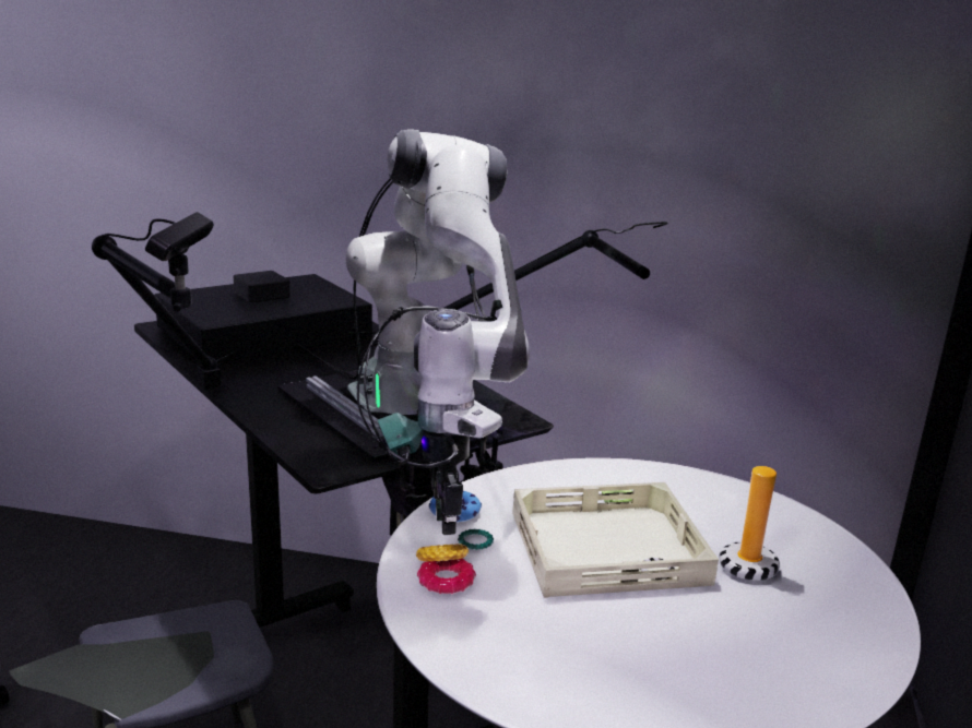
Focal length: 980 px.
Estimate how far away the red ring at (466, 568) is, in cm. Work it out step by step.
Actual span ≈ 9.4 cm
Edge pixels: (419, 579), (475, 574)
Span in pixels = √((475 - 419)² + (579 - 574)²) = 56 px
Depth = focal length × actual span / span in pixels = 980 × 9.4 / 56 = 164.5 cm
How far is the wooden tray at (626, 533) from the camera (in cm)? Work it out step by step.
Actual span ≈ 31.0 cm
Edge pixels: (524, 543), (698, 531)
Span in pixels = √((698 - 524)² + (543 - 531)²) = 174 px
Depth = focal length × actual span / span in pixels = 980 × 31.0 / 174 = 174.6 cm
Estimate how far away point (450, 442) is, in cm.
151.2
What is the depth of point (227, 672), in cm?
231.2
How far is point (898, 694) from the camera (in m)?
1.436
